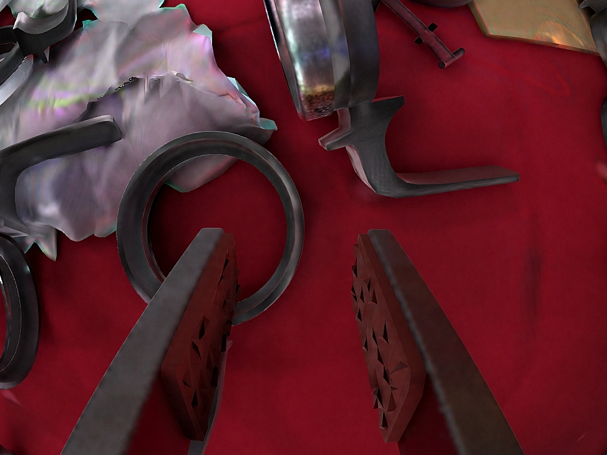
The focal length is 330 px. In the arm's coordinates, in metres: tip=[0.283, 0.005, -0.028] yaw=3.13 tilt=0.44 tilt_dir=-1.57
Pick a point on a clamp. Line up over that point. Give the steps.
Clamp: at (26, 332)
Going straight down, the gripper lands at: (296, 256)
Gap right in the image ~ -0.142 m
Gap up in the image ~ -0.044 m
Image right, in the arm's axes = (cos(yaw), sin(yaw)) = (cos(3.13), sin(3.13)) = (-1.000, 0.012)
Image up, in the arm's axes = (-sin(yaw), cos(yaw)) = (-0.012, -1.000)
Move = gap right * image right + gap up * image up = -0.142 * (-1.000, 0.012) + (-0.044) * (-0.012, -1.000) = (0.143, 0.042) m
Goal = tip + move = (0.283, 0.005) + (0.143, 0.042) = (0.426, 0.047) m
Length of the move = sqrt(0.143**2 + 0.042**2) = 0.149 m
Lined up already (within 0.02 m)? 0.149 >= 0.02, so no
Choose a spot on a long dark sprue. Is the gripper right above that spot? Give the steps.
Long dark sprue: at (407, 16)
Going straight down, the gripper lands at: (296, 256)
Gap right in the image ~ 0.051 m
Gap up in the image ~ 0.111 m
Image right, in the arm's axes = (cos(yaw), sin(yaw)) = (cos(3.13), sin(3.13)) = (-1.000, 0.012)
Image up, in the arm's axes = (-sin(yaw), cos(yaw)) = (-0.012, -1.000)
Move = gap right * image right + gap up * image up = 0.051 * (-1.000, 0.012) + 0.111 * (-0.012, -1.000) = (-0.052, -0.110) m
Goal = tip + move = (0.283, 0.005) + (-0.052, -0.110) = (0.231, -0.105) m
Length of the move = sqrt((-0.052)**2 + (-0.110)**2) = 0.122 m
Lined up (within 0.02 m)? 0.122 >= 0.02, so no
